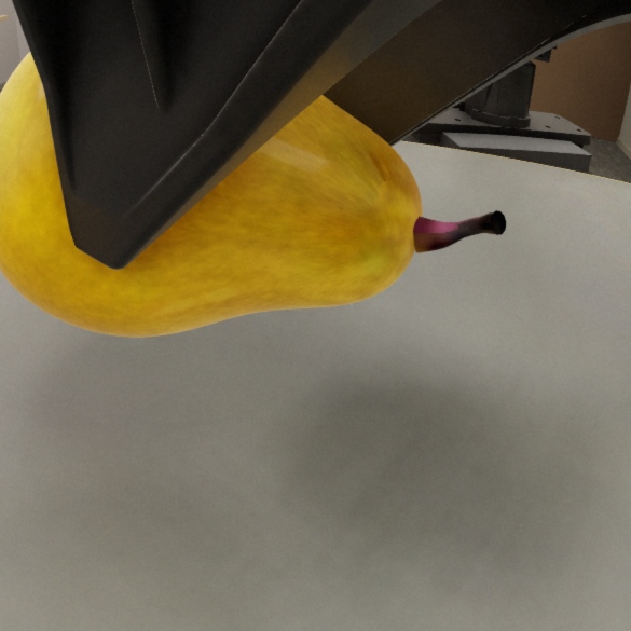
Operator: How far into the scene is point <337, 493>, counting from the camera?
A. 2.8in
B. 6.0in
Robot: B
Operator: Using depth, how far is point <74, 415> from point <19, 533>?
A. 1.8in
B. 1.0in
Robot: A
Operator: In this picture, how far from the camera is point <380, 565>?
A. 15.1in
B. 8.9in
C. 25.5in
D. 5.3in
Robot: D
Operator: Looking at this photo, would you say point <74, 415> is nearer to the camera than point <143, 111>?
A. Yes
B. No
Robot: B
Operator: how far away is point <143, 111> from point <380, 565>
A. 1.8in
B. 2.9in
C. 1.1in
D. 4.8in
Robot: D
